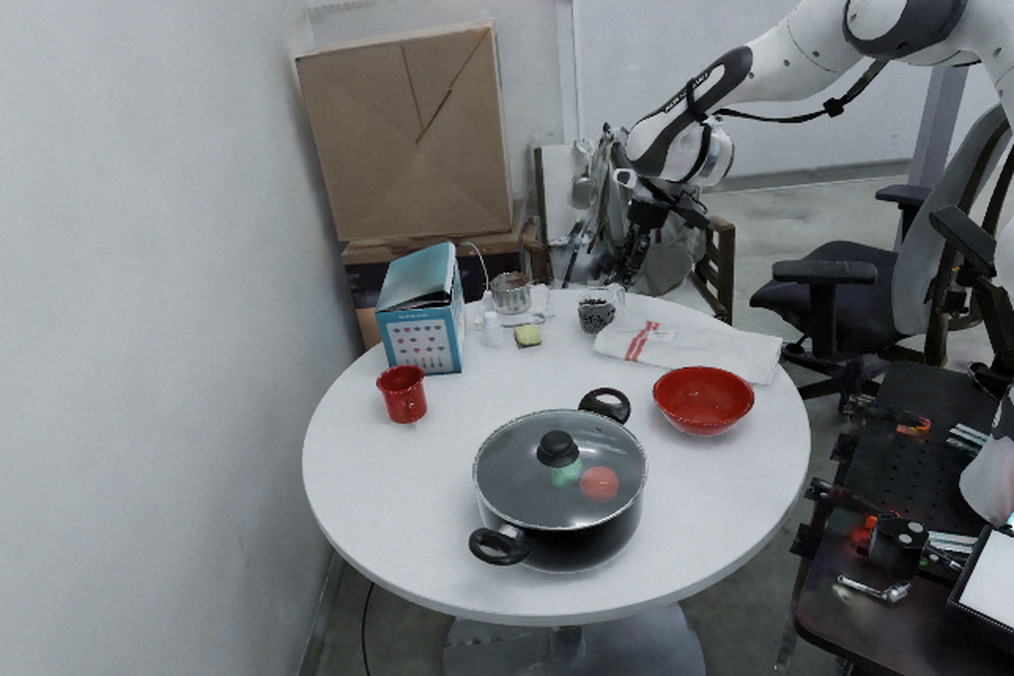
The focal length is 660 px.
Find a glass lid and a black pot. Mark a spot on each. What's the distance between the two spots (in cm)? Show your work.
Glass lid: pixel (547, 473), depth ≈ 89.5 cm
Black pot: pixel (553, 544), depth ≈ 85.3 cm
Difference in the image plane ≈ 8.4 cm
Depth difference = 89.5 - 85.3 = 4.2 cm
Total distance = √(difference in the image plane² + depth difference²) = √(8.4² + 4.2²) = 9.4 cm
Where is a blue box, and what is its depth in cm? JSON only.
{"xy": [416, 281], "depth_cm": 132.7}
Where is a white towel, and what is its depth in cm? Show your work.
Position in the image: (758, 355)
Edges: (600, 331), (777, 362)
Apparent size = √((777 - 600)² + (362 - 331)²) = 180 px
True size ≈ 33.5 cm
Depth = focal length × true size / apparent size = 660 × 33.5 / 180 = 122.8 cm
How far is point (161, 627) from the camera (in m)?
1.098
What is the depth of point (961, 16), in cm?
66.5
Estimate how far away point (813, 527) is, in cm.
88.0
